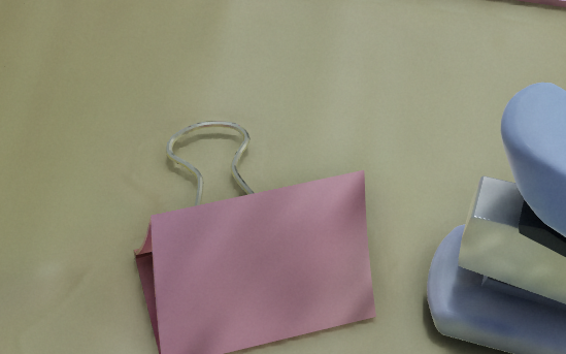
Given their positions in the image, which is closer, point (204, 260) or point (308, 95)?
point (204, 260)

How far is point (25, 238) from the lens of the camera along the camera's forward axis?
0.34 metres

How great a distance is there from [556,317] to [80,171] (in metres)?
0.12

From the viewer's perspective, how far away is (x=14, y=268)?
0.33 m

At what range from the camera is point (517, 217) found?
0.30 meters

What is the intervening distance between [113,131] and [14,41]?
0.135 ft

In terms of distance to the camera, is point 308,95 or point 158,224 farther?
point 308,95

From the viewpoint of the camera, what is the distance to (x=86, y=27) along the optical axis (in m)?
0.38

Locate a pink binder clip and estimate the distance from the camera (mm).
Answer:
(277,281), 322 mm

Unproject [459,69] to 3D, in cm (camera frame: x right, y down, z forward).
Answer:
(4.7, -2.8, 38.2)

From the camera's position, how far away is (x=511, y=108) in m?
0.29

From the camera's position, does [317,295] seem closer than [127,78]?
Yes

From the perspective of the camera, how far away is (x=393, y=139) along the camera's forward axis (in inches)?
14.31

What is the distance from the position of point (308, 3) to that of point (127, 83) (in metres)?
0.06

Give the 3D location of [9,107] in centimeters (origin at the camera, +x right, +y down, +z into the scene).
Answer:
(-6.8, -1.7, 36.1)

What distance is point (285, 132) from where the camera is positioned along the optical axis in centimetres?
36.3

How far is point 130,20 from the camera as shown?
15.17 inches
